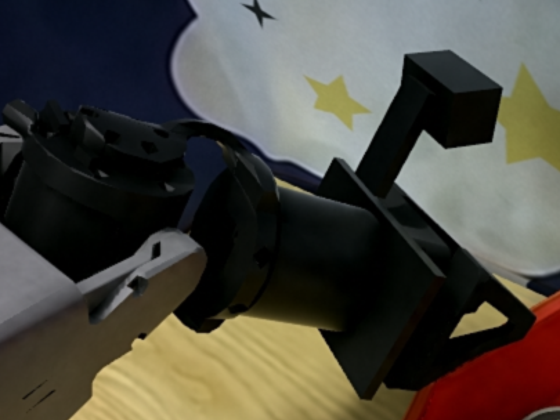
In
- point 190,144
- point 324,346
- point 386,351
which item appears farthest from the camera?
point 190,144

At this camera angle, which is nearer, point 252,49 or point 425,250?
point 425,250

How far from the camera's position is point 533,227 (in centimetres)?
50.2

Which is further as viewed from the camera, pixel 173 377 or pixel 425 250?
pixel 173 377

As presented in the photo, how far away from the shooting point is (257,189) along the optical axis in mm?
304

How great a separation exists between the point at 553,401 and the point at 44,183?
329 millimetres

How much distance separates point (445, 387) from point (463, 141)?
0.16 meters

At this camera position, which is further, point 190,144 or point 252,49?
point 190,144

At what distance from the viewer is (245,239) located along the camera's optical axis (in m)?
0.31

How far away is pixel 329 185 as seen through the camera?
1.269 feet

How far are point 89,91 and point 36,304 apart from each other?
342mm

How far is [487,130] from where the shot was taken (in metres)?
0.32

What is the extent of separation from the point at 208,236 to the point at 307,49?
227 millimetres

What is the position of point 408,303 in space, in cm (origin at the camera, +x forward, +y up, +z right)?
(31.8, -3.8, 5.2)

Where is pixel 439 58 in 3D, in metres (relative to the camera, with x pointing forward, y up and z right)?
(0.333, 0.063, 0.067)

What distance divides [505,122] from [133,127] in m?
0.25

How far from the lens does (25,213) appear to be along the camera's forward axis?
278mm

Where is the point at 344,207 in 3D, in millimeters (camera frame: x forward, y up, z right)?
(343, 1, 28)

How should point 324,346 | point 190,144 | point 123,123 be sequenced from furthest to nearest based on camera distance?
point 190,144 > point 324,346 > point 123,123

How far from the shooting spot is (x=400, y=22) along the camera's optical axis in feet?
1.52

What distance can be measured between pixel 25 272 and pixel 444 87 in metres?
0.17

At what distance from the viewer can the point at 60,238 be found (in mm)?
274

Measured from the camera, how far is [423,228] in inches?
14.02
